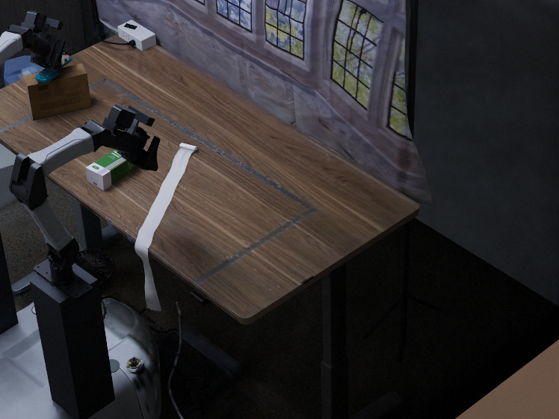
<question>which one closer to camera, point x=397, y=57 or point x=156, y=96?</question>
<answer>point x=397, y=57</answer>
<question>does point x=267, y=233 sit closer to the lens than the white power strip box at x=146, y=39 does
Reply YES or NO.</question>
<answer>YES</answer>
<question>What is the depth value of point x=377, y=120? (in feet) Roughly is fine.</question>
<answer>14</answer>
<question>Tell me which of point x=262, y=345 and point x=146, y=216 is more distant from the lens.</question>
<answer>point x=262, y=345</answer>
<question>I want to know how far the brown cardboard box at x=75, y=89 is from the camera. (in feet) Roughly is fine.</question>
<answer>16</answer>
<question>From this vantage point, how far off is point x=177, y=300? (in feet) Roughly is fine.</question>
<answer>17</answer>
